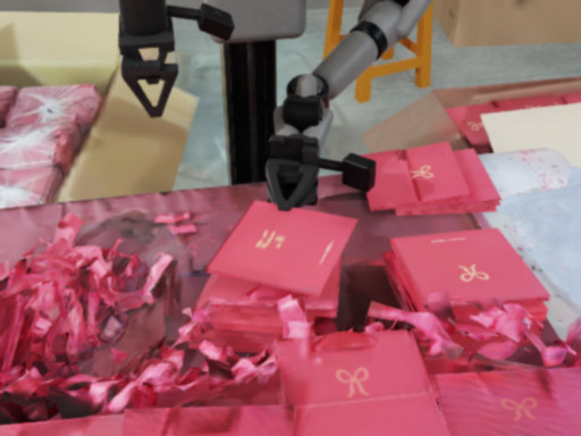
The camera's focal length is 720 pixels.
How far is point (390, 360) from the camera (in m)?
0.693
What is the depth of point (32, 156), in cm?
128.5
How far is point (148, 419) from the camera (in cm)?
63.2
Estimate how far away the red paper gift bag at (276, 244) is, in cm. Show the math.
Real size ~ 13.7 cm
Endpoints: (229, 234), (338, 258)
Size in pixels = sqrt((338 - 229)**2 + (258 - 234)**2) = 112 px
Depth = focal length * real size / size in pixels = 720 * 13.7 / 112 = 88.1 cm
